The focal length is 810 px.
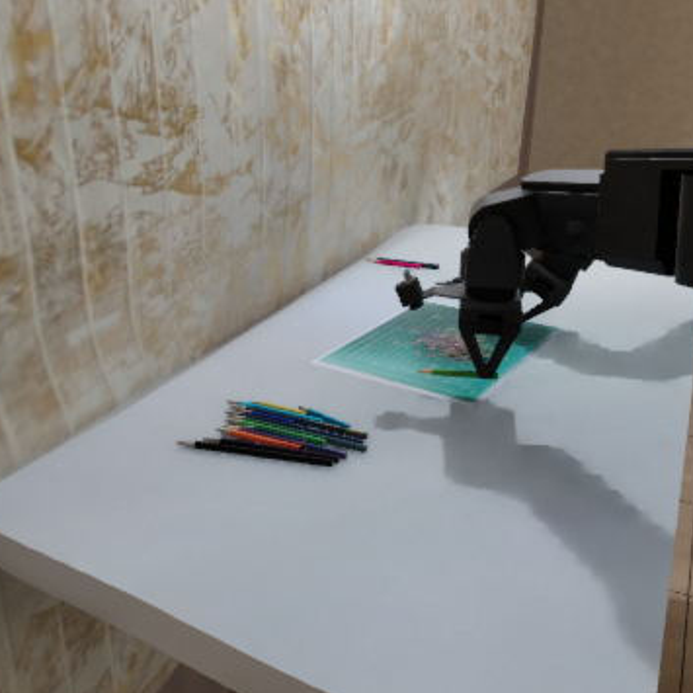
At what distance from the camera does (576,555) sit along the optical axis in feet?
2.223

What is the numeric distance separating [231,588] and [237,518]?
95 mm

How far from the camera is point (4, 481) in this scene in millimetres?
759

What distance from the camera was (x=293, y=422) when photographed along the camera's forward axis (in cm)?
87.5

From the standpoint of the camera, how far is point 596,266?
58.86 inches

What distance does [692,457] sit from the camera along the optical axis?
2.362 m

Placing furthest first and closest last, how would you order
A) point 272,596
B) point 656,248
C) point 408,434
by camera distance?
point 408,434 > point 656,248 > point 272,596

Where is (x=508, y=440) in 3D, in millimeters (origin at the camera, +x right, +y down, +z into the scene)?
(170, 99, 861)

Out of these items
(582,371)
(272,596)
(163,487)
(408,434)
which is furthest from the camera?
(582,371)

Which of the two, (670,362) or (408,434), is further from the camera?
(670,362)

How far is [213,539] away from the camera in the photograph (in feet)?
2.238

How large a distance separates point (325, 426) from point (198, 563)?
9.88 inches

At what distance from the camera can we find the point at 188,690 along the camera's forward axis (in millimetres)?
1349

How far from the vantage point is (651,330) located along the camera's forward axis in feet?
3.876

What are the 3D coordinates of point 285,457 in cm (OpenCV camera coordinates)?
(-6.0, 11.0, 80.4)

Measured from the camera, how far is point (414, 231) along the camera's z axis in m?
1.728

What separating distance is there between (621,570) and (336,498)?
248 millimetres

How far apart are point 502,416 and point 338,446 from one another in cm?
19.9

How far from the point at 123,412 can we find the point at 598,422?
20.71 inches

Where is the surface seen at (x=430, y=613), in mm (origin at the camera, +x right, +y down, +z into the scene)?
(62, 197, 605)

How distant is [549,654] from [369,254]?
3.453 feet

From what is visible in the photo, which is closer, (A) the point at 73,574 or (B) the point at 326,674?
(B) the point at 326,674
